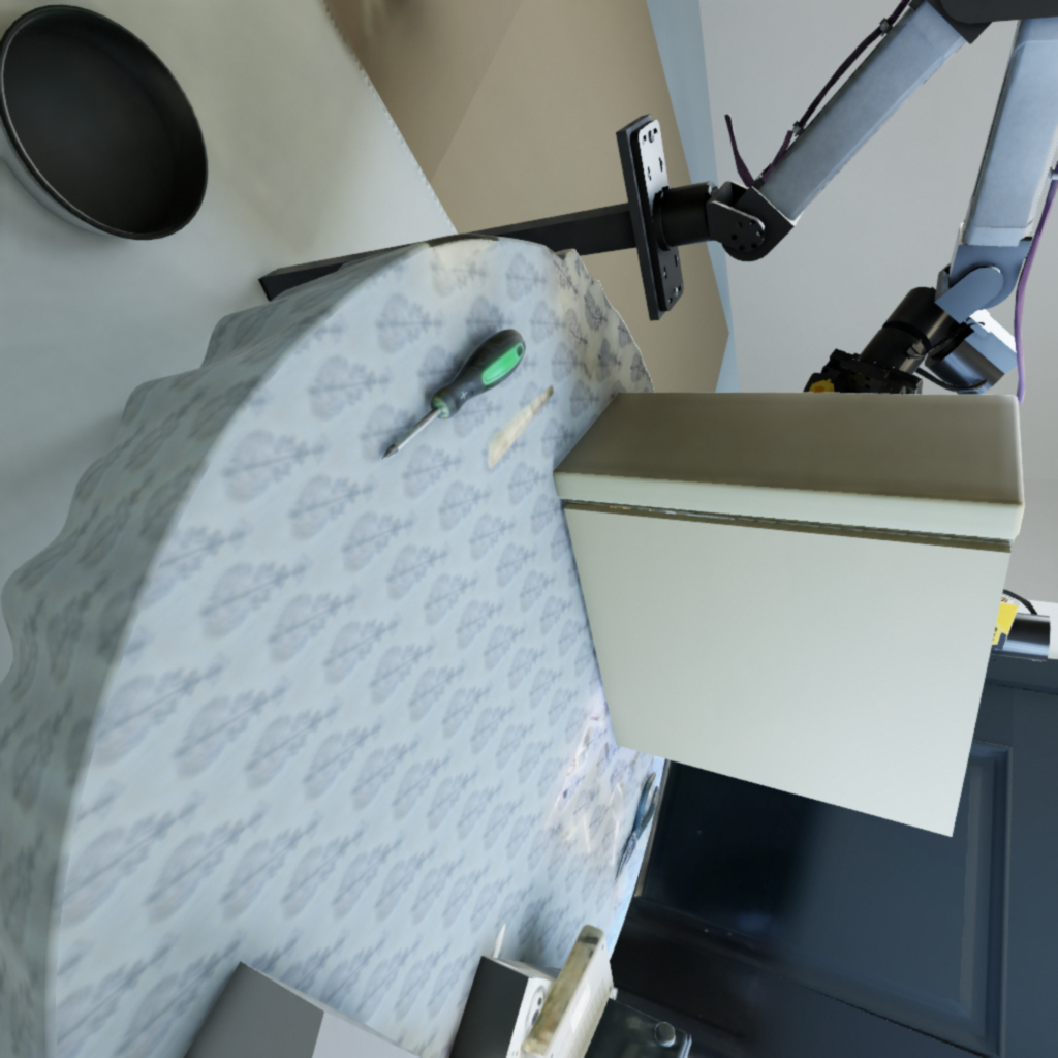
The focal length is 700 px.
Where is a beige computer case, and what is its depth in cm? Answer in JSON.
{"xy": [895, 559], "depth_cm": 53.3}
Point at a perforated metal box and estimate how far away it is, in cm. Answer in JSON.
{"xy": [491, 1016], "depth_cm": 59.0}
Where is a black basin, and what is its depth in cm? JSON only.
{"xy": [142, 151], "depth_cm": 96.5}
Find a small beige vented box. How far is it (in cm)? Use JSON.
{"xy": [568, 1029], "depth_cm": 61.1}
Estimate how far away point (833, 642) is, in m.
0.607
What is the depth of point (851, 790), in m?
0.706
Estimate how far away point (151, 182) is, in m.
0.979
